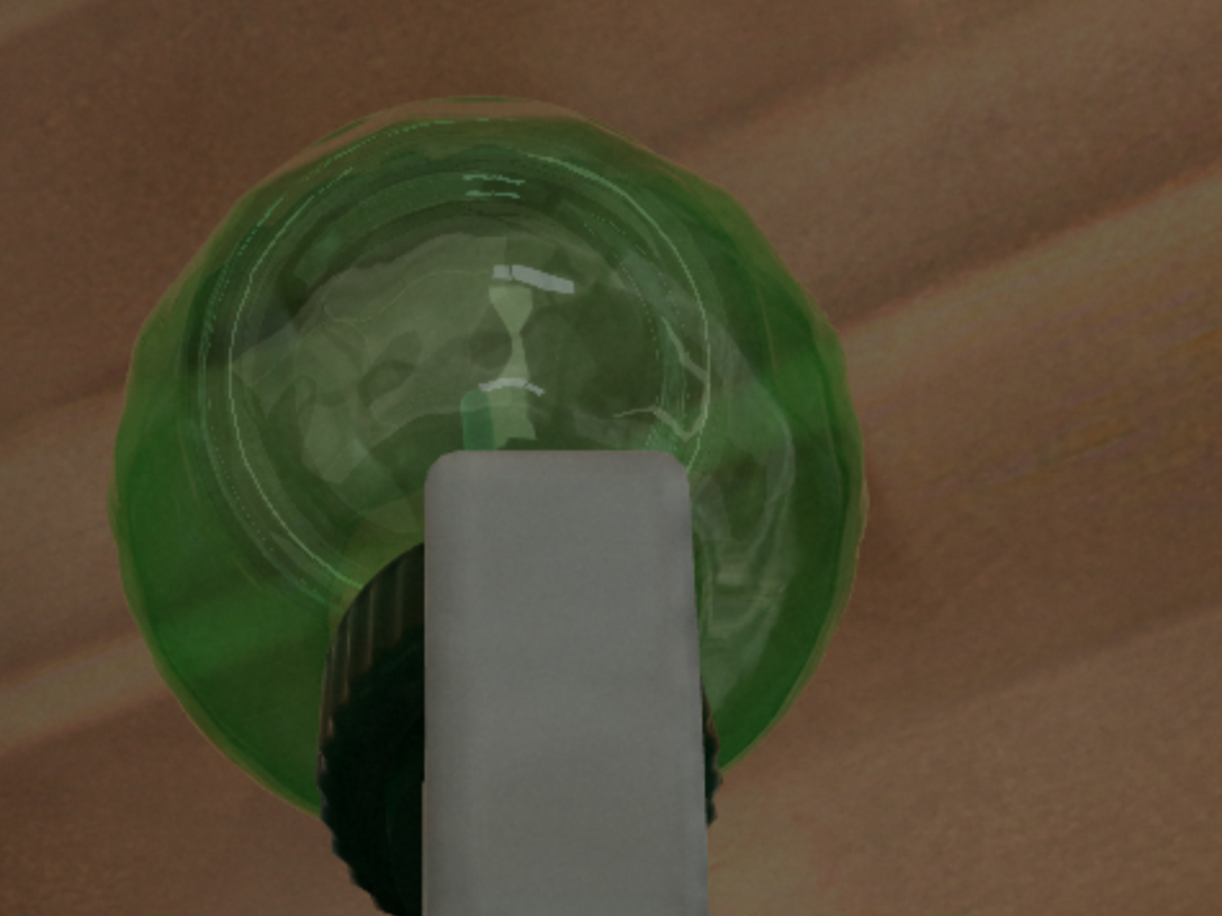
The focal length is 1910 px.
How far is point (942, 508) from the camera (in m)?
0.275
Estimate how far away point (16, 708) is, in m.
0.285
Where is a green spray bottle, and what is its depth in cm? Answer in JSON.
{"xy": [394, 423], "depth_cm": 17.4}
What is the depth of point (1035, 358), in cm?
26.8
